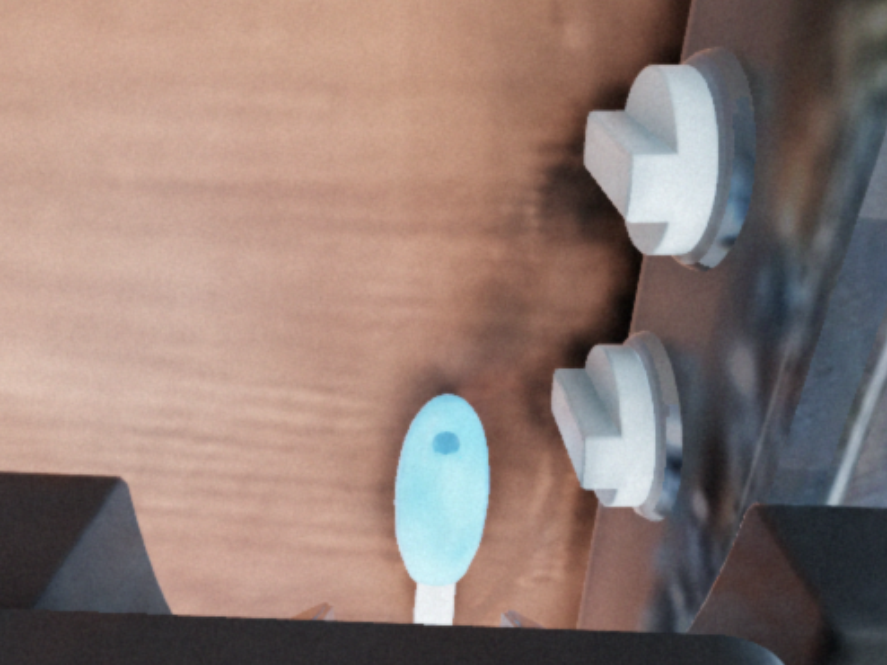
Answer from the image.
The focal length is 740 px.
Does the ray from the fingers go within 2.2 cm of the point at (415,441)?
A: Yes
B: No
B
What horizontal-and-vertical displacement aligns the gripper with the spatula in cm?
0.6 cm right, then 1.9 cm up
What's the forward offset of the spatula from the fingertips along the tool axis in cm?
0.8 cm
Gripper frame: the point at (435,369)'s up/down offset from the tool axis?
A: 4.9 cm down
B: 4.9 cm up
B
